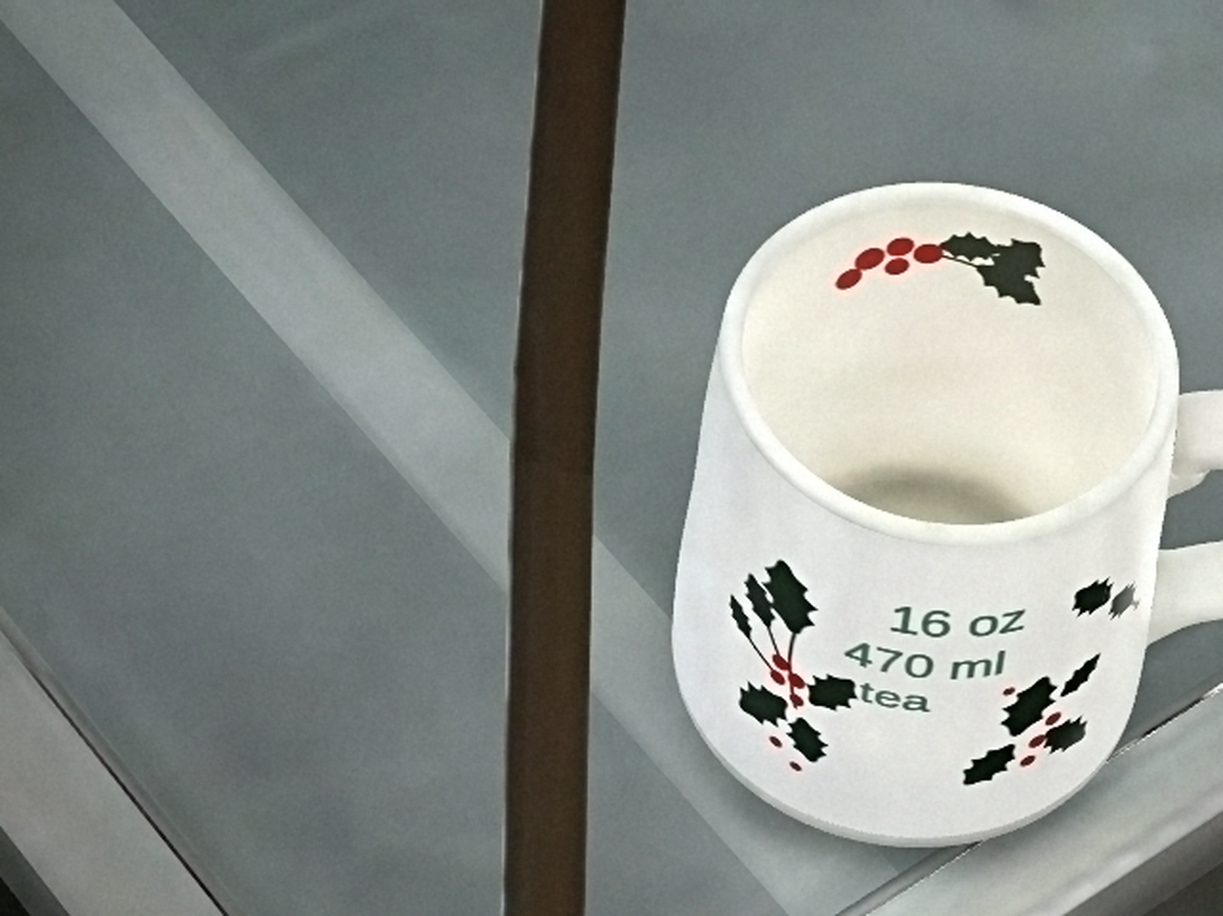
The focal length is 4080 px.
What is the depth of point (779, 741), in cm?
81.9
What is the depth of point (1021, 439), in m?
0.86
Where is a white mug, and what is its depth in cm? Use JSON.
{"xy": [958, 544], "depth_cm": 75.7}
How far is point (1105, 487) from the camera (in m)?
0.77
